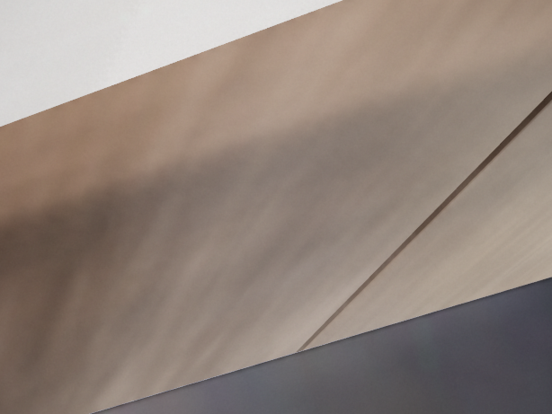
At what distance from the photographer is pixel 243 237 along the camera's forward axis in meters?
0.429

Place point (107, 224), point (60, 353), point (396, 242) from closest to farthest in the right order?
point (107, 224), point (60, 353), point (396, 242)

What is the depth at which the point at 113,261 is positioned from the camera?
0.390m

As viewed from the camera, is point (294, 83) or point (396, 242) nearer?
point (294, 83)

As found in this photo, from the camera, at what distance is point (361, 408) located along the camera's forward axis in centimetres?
19.1

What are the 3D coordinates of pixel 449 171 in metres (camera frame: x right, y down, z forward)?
(0.044, -0.009, 0.467)

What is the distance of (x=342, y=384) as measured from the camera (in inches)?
7.54

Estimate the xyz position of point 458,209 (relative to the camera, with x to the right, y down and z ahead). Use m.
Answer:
(0.054, 0.001, 0.539)

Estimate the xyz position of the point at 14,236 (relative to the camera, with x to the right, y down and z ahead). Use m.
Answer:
(-0.047, 0.005, 0.329)

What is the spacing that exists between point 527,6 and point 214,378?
164mm

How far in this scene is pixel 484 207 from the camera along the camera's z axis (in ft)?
1.832

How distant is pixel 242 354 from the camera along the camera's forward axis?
64.0cm

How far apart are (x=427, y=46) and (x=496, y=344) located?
0.461ft

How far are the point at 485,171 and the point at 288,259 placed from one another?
58 millimetres

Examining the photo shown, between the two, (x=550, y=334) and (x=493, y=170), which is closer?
(x=550, y=334)

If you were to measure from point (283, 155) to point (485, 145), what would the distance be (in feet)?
0.342

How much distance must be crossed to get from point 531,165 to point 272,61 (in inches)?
9.36

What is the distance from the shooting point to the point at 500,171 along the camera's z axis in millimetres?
505

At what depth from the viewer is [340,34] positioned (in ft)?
0.972

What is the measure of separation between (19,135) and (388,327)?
0.094 metres

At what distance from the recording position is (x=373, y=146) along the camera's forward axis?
0.395m

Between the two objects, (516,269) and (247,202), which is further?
(516,269)

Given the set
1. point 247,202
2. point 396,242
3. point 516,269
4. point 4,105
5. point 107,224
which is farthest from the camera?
point 516,269
